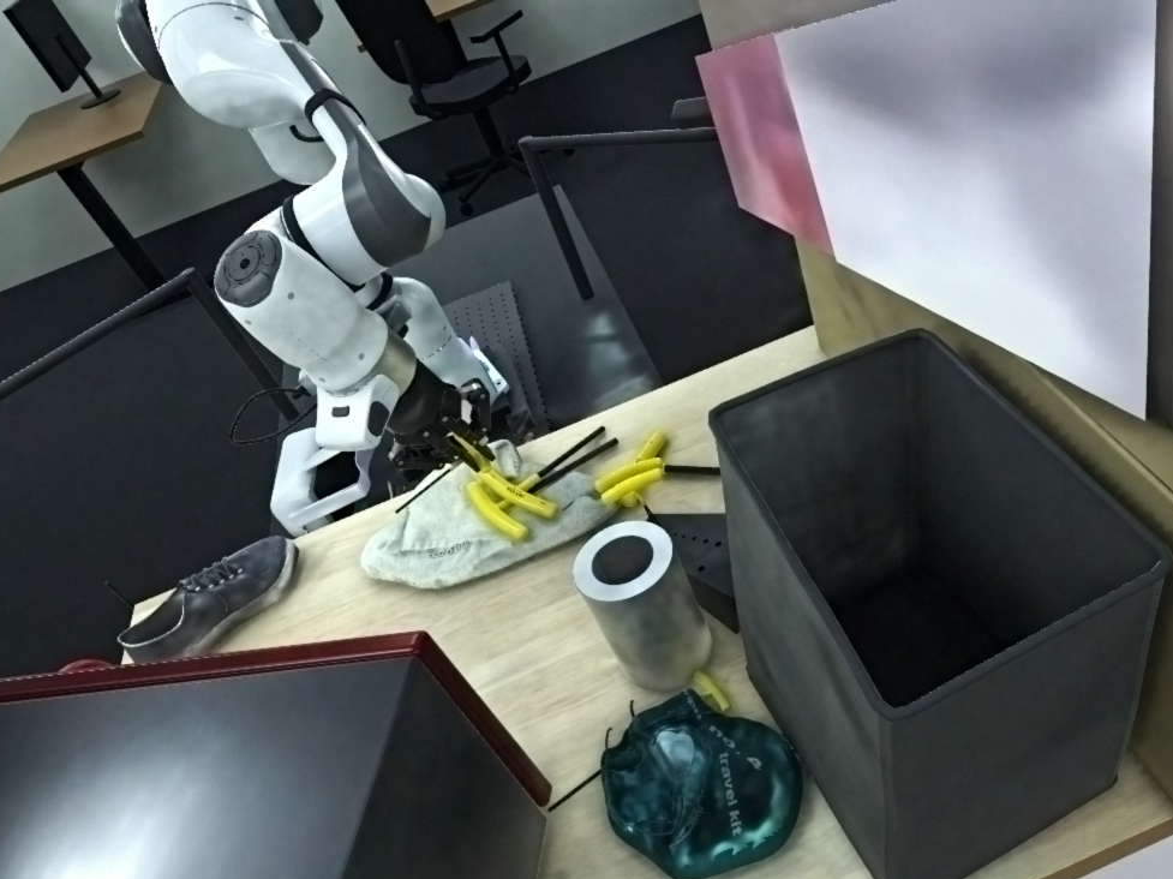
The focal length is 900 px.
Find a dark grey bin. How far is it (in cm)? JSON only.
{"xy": [934, 522], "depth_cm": 87.5}
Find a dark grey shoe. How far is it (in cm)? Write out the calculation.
Position in the image: (209, 615)
Edges: (193, 575), (234, 629)
Apparent span = √((234 - 193)² + (629 - 575)²) = 68 px
Physical span ≈ 8.5 cm
Depth = focal length × physical span / apparent span = 900 × 8.5 / 68 = 112.5 cm
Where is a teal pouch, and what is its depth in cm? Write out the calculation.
Position in the image: (677, 813)
Edges: (658, 866), (731, 716)
Apparent span = √((731 - 658)² + (866 - 716)²) = 167 px
Physical span ≈ 14.7 cm
Depth = focal length × physical span / apparent span = 900 × 14.7 / 167 = 79.2 cm
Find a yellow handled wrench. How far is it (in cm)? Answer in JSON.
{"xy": [504, 489], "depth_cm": 114.9}
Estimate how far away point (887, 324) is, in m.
0.93
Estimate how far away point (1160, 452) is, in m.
0.56
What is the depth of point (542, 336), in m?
1.74
